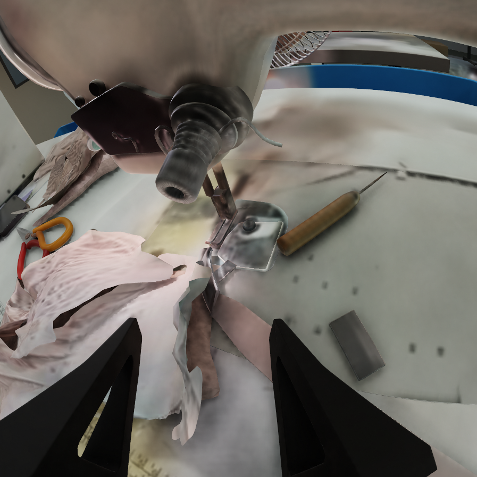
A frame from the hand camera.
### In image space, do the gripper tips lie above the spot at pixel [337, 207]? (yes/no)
No.

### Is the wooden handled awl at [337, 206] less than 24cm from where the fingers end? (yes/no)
Yes.

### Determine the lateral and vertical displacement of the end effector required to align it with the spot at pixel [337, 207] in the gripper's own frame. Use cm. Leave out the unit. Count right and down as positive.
[+8.9, -1.8]

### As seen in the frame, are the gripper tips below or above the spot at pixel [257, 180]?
Below.

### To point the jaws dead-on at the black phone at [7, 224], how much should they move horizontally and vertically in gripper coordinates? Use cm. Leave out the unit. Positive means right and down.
[-36.5, +8.5]

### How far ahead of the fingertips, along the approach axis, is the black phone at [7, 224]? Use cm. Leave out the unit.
24.8

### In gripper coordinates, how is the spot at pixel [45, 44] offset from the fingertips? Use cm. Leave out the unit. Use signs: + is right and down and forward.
[-5.9, -11.3, +2.4]

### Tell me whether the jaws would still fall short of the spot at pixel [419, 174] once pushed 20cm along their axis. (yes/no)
No.

